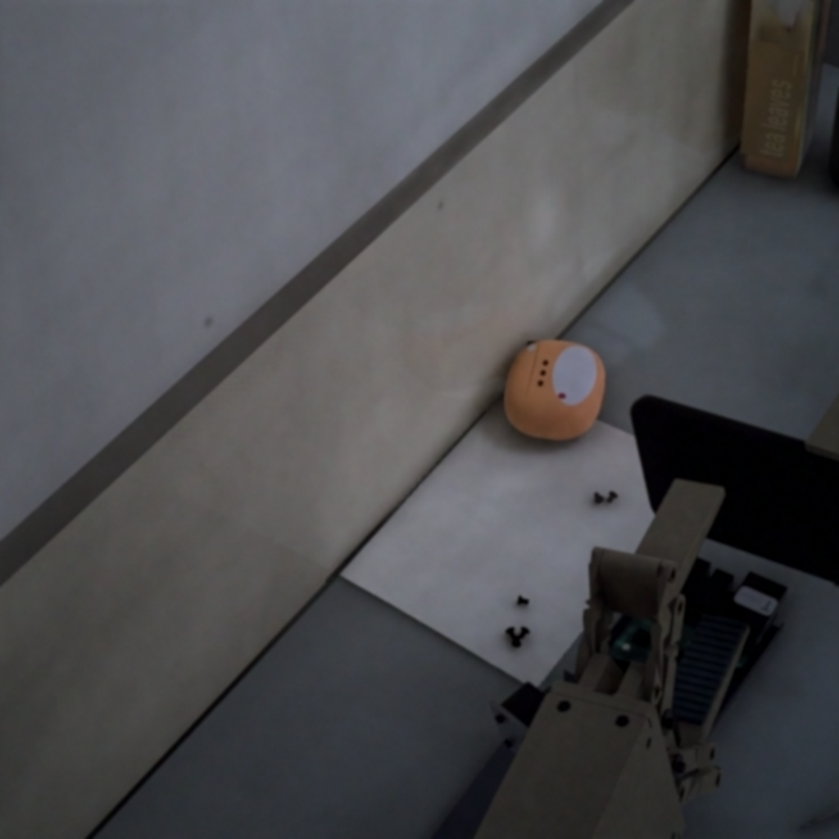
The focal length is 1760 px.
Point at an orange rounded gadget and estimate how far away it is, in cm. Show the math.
Pixel: (562, 399)
Edges: (506, 381), (602, 397)
Size in pixels = sqrt((602 - 506)**2 + (397 - 381)**2) = 97 px
Real size ~ 5.4 cm
Distance = focal length * real size / size in pixels = 1760 * 5.4 / 97 = 98.0 cm
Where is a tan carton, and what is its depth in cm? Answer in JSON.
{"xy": [792, 79], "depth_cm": 106.7}
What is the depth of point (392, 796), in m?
0.829
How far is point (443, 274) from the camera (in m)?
0.893
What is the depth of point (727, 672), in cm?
73.1
